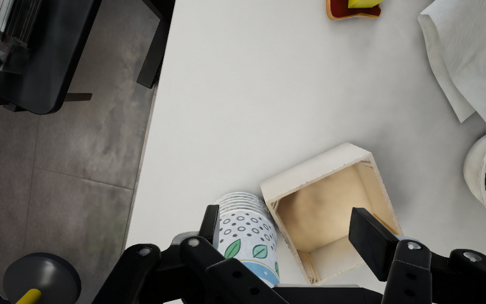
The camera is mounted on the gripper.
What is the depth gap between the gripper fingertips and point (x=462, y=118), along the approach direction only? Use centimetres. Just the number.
19.6

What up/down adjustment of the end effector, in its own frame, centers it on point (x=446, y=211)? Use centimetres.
10.0 down

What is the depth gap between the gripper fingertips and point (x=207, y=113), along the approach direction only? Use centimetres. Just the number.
19.2

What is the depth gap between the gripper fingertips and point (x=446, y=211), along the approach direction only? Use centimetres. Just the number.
19.9

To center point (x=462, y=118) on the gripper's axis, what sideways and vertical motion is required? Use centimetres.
27.3 to the right / 3.7 up

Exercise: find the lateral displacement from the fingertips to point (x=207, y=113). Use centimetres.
6.5 to the left

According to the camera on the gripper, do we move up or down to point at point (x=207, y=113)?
up

